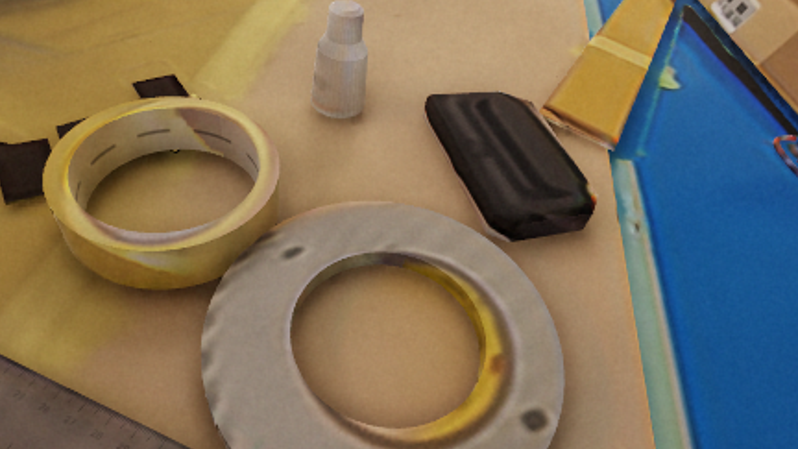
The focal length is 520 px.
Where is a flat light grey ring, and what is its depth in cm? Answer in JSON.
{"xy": [514, 431], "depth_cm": 18.1}
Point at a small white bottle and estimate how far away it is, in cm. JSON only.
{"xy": [335, 84], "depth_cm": 28.4}
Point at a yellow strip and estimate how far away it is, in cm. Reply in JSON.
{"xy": [593, 109], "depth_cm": 34.5}
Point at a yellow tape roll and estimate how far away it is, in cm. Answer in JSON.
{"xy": [215, 122], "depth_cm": 24.5}
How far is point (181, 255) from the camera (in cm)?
19.5
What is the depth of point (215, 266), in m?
0.209
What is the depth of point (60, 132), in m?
0.254
